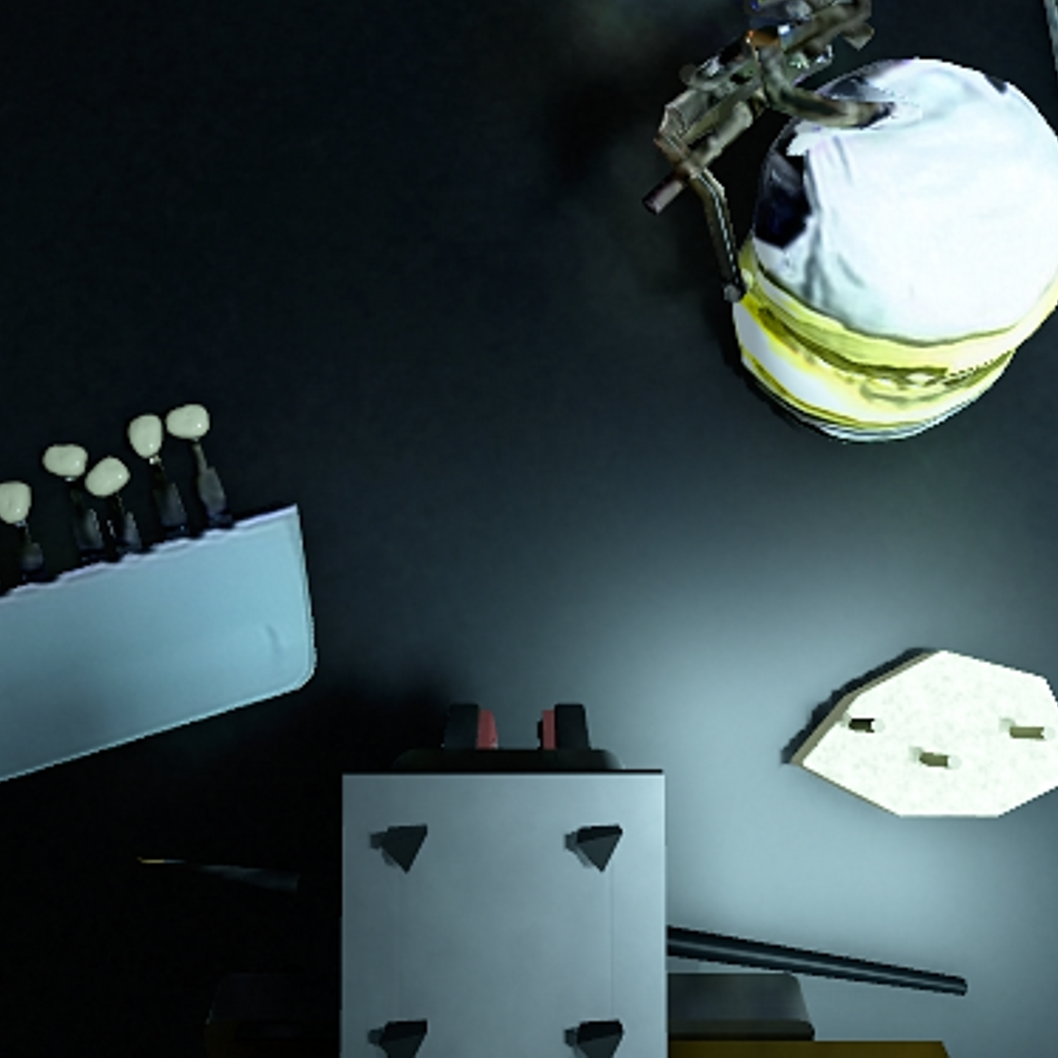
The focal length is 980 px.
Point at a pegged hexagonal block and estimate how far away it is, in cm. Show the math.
Position in the image: (898, 719)
Opposite edges: (846, 791), (1049, 690)
Span in pixels = √((1049 − 846)² + (791 − 690)²) = 227 px
Actual span ≈ 5.2 cm
Distance from the camera = focal length × actual span / span in pixels = 980 × 5.2 / 227 = 22.4 cm
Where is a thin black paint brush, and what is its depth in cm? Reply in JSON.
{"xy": [728, 946], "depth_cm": 21.5}
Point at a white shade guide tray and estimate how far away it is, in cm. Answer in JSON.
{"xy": [89, 637], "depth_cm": 22.8}
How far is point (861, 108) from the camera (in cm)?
19.1
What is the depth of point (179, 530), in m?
0.237
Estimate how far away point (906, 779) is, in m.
0.217
